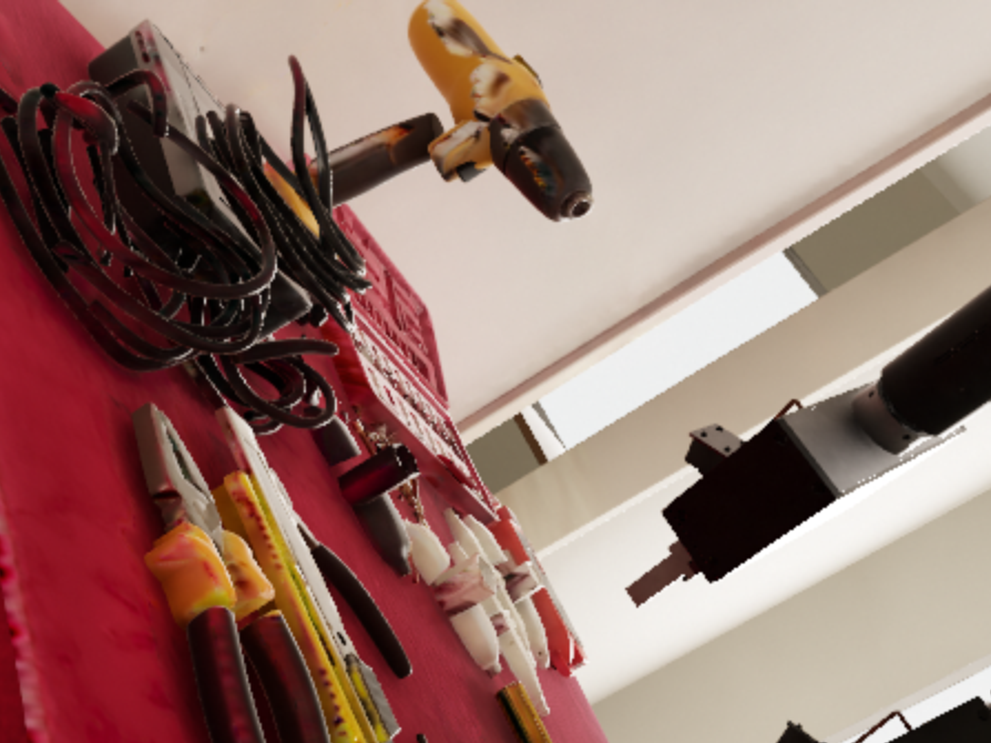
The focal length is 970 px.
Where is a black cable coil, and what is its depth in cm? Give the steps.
Pixel: (213, 245)
Endpoints: (35, 88), (234, 352)
Size in the image = √((234 − 35)² + (352 − 88)²) = 331 px
Physical size ≈ 12.1 cm
Distance = focal length × physical size / size in the image = 970 × 12.1 / 331 = 35.5 cm
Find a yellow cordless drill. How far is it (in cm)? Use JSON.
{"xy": [528, 158], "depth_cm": 55.0}
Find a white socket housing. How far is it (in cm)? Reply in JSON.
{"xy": [466, 597], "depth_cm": 55.6}
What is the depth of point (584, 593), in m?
2.444
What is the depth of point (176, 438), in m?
0.324
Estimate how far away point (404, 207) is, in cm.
92.7
